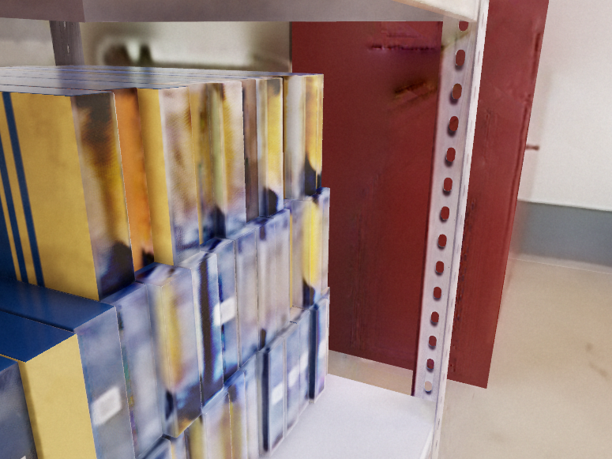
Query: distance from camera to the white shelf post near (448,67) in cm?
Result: 42.3 centimetres
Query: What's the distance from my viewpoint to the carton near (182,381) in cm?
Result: 31.9 centimetres
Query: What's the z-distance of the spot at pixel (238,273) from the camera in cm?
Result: 37.2 centimetres
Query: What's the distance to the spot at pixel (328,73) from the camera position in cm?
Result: 103.0 centimetres
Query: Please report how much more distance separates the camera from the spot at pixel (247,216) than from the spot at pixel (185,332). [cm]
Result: 8.1 centimetres
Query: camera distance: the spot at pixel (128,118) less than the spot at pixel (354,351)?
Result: yes
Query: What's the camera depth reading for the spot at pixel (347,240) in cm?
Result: 111.3 centimetres
